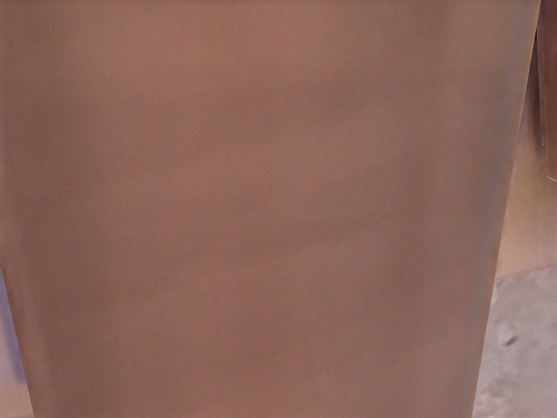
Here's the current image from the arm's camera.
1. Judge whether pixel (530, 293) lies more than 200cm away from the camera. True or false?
False.
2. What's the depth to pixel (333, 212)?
8.8cm.
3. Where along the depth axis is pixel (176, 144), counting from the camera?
7.4cm.
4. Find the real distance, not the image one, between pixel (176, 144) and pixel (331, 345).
4.3cm.
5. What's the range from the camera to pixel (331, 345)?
9.8cm.
